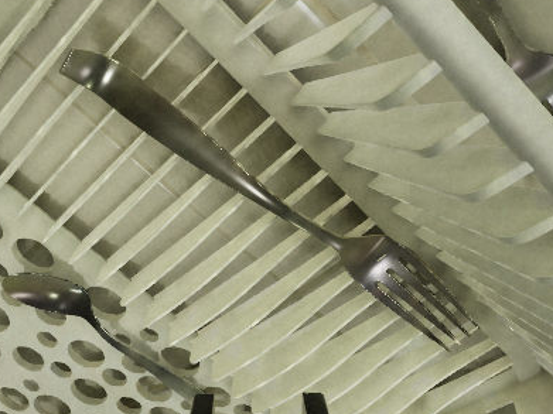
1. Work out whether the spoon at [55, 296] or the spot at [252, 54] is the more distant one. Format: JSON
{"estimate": "spoon at [55, 296]"}
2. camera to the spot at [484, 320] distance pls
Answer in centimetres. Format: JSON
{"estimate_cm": 28.5}
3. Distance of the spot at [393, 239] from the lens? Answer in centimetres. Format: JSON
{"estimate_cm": 26.9}
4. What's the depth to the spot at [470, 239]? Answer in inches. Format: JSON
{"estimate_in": 7.9}
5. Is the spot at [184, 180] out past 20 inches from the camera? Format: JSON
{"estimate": false}
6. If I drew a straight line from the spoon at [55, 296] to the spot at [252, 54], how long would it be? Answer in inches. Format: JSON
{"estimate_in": 6.8}
